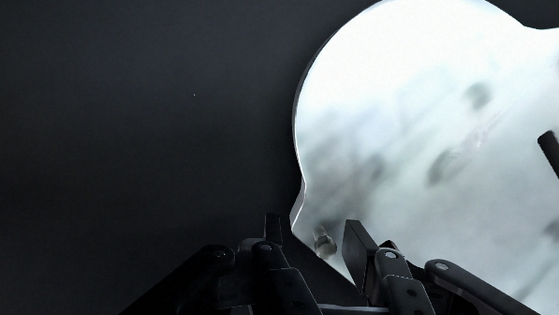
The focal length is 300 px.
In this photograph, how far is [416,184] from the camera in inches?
6.90

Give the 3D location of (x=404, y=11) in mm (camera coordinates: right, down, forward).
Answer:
(63, -74, 156)

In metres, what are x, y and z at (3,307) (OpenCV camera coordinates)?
(-0.189, 0.102, 0.205)

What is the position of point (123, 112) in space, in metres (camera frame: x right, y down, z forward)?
(-0.094, -0.027, 0.181)

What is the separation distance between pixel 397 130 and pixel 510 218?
0.090 meters

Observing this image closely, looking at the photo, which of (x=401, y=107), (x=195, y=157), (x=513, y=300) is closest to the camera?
(x=513, y=300)

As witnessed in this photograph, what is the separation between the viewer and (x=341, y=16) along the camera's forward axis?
6.90 inches

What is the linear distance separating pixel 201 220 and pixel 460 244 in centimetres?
16.1

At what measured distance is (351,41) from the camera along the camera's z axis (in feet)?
0.519

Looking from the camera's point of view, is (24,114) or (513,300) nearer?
(513,300)

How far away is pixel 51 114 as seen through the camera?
0.180 meters

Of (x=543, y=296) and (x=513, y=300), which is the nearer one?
(x=513, y=300)

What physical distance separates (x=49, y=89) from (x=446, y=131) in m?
0.229

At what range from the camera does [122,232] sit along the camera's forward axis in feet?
0.646

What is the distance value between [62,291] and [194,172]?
0.410 ft

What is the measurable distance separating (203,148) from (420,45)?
13.5cm

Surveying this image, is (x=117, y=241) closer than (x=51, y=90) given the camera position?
No

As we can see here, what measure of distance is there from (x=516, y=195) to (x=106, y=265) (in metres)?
0.260

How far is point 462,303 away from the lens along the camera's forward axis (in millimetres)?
116

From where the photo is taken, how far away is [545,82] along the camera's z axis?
166mm

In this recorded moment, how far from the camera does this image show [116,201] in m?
0.192

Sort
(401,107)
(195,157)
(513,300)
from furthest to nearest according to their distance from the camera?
1. (195,157)
2. (401,107)
3. (513,300)

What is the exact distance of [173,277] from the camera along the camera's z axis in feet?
0.316
